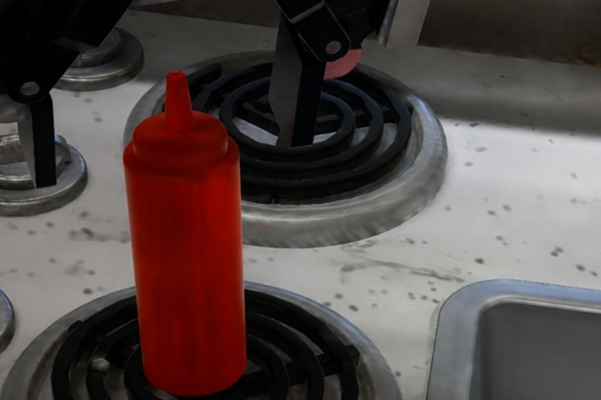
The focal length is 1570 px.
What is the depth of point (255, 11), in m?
0.742
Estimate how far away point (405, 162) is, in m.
0.651
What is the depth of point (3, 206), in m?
0.607
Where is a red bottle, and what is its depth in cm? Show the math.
Position in the image: (198, 332)
Endpoints: (130, 235), (241, 231)
Size in pixels = √((241 − 130)² + (235 − 231)²) = 111 px
Real size ≈ 3.4 cm
Distance from the camera = focal length × real size ÷ size in pixels = 1570 × 3.4 ÷ 111 = 48.1 cm
